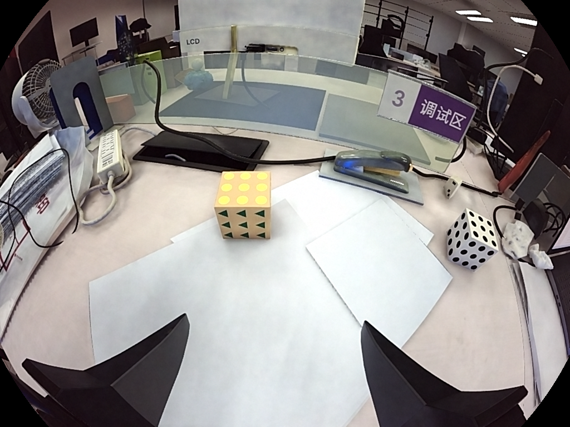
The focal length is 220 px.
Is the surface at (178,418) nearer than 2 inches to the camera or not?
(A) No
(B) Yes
(A)
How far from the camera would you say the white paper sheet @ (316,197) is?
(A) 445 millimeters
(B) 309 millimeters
(B)
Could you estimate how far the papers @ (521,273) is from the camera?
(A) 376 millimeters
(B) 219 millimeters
(B)
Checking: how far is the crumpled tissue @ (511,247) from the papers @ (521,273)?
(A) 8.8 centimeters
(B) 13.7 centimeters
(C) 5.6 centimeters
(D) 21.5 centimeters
(C)
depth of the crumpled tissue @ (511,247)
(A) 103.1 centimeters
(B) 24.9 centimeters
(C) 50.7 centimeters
(B)
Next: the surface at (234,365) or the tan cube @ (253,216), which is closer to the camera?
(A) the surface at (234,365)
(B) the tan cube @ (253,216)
(A)
